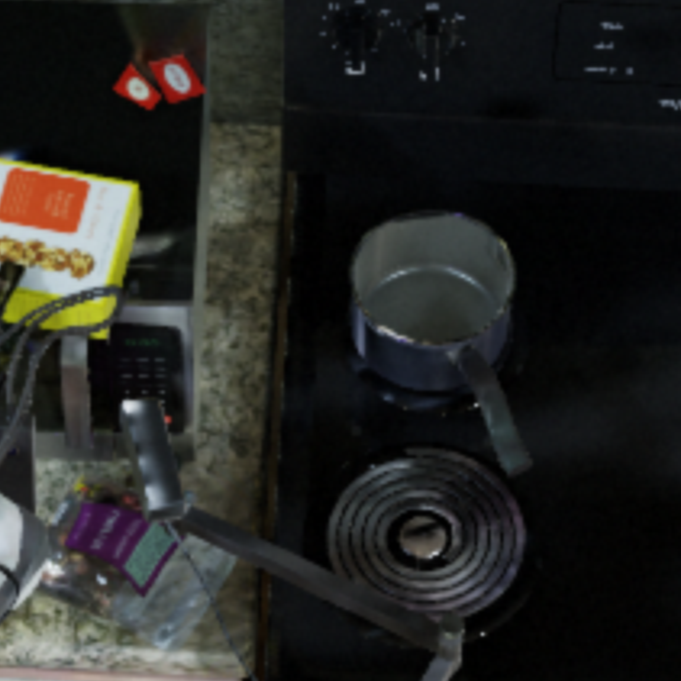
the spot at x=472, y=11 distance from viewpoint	12.0 feet
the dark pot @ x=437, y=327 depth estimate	12.3 feet
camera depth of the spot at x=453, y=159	12.6 feet
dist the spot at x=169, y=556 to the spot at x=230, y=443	0.6 feet
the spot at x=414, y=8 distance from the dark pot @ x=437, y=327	1.0 feet
